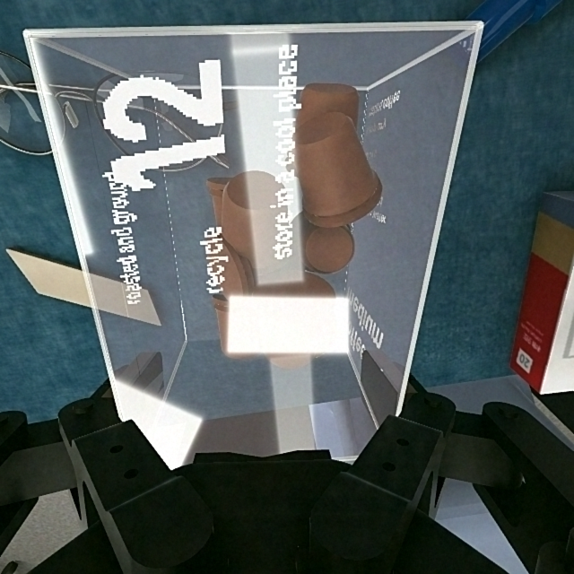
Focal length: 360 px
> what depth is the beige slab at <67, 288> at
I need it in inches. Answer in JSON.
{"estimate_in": 8.6}
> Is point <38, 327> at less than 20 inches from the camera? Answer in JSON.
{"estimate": true}
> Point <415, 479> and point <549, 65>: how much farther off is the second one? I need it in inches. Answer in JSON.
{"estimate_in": 4.9}
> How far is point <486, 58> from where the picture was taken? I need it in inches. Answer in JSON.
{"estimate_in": 7.4}
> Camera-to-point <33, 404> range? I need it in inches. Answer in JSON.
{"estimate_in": 10.1}
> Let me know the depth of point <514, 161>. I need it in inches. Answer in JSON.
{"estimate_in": 8.2}
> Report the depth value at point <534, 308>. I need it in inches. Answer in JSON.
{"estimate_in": 9.2}
